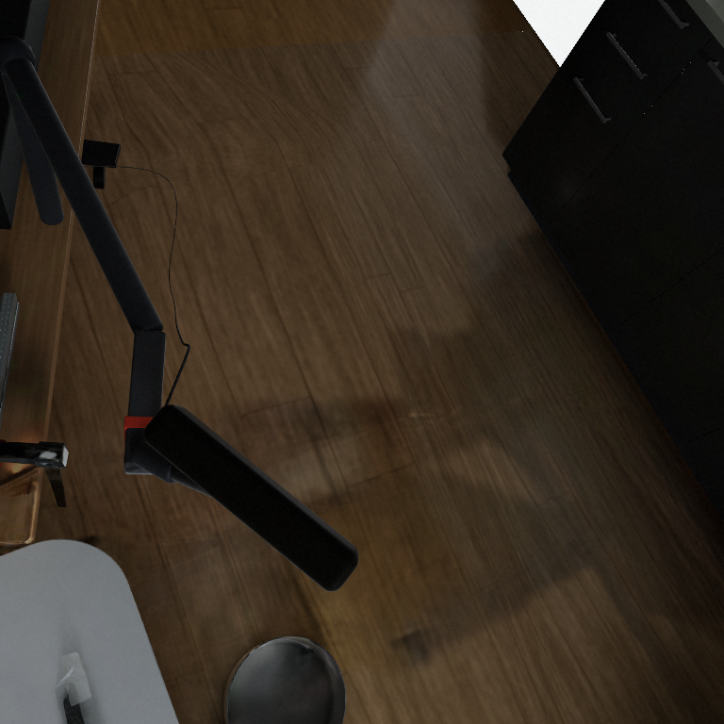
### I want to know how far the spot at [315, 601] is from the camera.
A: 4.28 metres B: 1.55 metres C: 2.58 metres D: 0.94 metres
B

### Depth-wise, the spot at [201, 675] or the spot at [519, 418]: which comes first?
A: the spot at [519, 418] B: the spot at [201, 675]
B

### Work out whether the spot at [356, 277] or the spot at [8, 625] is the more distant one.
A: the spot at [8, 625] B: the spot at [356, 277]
B

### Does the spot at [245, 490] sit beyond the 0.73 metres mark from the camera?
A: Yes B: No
B

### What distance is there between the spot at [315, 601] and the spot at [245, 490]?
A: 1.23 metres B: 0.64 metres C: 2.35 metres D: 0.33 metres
A

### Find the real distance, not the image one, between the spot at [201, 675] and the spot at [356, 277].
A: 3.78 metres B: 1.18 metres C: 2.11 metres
B

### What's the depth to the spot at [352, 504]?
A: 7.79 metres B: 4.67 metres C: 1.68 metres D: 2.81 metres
C

